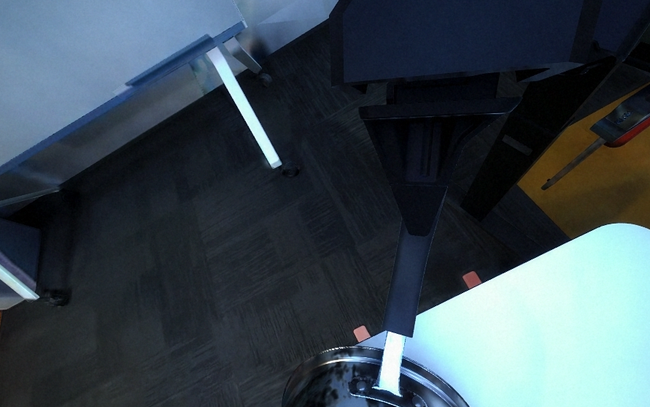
The point at column 163, row 183 or the point at column 385, row 36: which one is nearer the camera?
Answer: the point at column 385, row 36
Give me the depth of the point at column 258, row 160. A rough figure will do.
Answer: around 1.2 meters
For my depth test, please say which of the point at column 79, row 312 and the point at column 92, row 217 is the farther object.
Answer: the point at column 92, row 217
What's the length of the vector from the point at column 429, row 220 to the point at column 92, row 217? A rough figure will do.
Answer: around 1.9 meters
Which is closer to the camera if you compare the point at column 429, row 220 and the point at column 300, row 42?
Answer: the point at column 429, row 220
